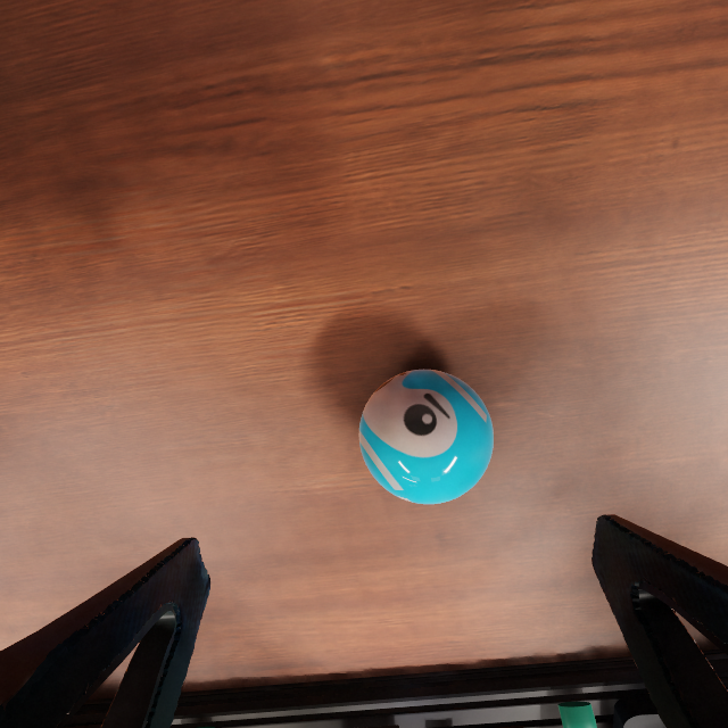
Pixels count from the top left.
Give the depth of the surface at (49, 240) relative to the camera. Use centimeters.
18.8 centimeters
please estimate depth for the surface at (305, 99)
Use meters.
0.167 meters
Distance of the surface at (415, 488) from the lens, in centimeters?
15.5 centimeters
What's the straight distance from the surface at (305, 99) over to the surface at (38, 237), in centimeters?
14.2 centimeters
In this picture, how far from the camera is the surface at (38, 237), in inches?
7.4 inches
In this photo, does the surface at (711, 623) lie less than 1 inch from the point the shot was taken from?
no
